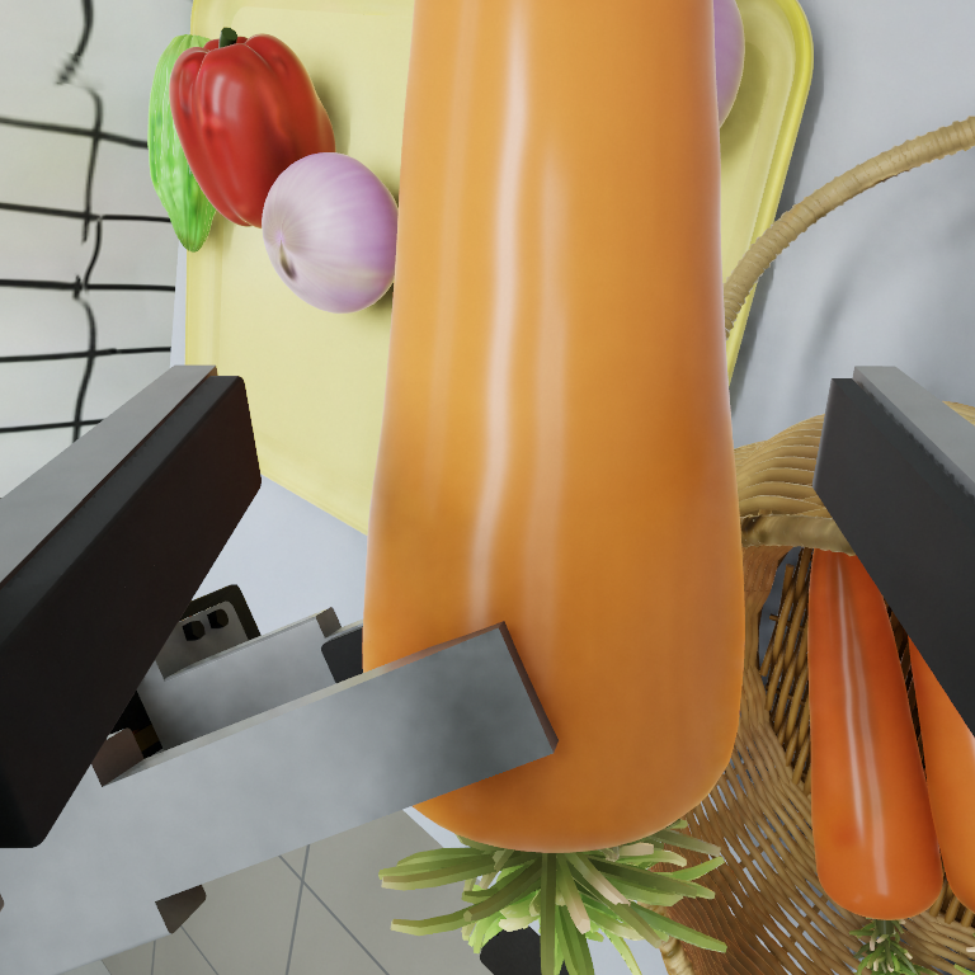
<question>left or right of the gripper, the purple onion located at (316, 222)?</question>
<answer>Left, no doubt.</answer>
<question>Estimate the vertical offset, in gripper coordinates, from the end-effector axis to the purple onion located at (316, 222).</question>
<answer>In the gripper frame, the vertical correction needed to align with the purple onion located at (316, 222) is 42 millimeters down.</answer>
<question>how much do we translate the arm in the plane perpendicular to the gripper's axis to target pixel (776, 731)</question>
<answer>104 millimeters to the right and 226 millimeters down in the gripper's frame.</answer>
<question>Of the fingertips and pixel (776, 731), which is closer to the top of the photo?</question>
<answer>The fingertips are nearer the top of the photo than pixel (776, 731).</answer>
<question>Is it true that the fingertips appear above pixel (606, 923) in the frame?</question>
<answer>Yes.</answer>
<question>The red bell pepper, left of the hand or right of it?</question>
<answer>Left for the red bell pepper.</answer>
